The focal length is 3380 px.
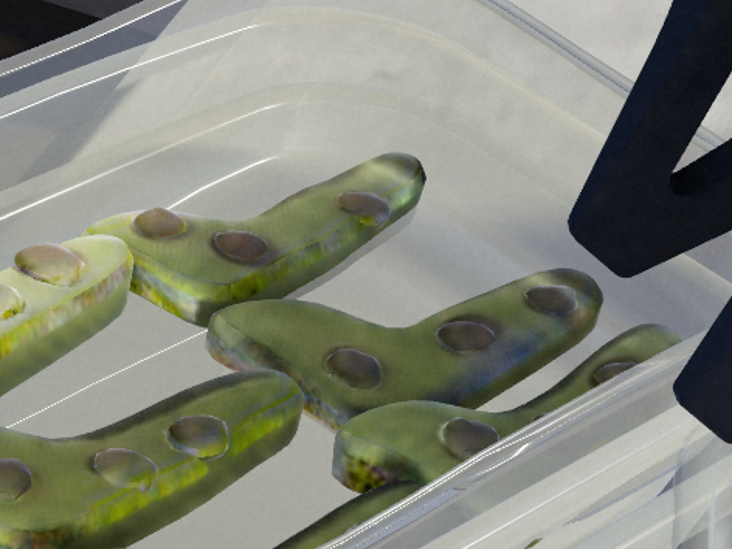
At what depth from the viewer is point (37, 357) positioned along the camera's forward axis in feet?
1.78

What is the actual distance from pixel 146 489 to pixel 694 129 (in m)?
0.10

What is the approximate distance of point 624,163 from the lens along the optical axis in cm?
47.9

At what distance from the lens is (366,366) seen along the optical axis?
553 millimetres

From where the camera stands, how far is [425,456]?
528mm

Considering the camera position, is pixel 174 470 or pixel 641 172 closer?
pixel 641 172

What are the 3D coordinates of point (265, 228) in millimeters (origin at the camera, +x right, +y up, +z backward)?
(-17, 8, -579)

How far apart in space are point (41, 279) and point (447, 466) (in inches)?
2.90

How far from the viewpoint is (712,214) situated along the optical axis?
0.49m

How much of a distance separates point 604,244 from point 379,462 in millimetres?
62

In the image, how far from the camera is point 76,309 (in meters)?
0.55

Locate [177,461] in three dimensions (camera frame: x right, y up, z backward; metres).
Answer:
(-0.029, -0.029, -0.516)

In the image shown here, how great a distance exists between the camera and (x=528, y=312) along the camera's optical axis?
0.57 m

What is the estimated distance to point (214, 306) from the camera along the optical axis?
0.56 metres

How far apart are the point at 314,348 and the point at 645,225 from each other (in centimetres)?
8.6

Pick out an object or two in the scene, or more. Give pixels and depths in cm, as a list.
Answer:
- green cookie (30, 307): 53.9 cm
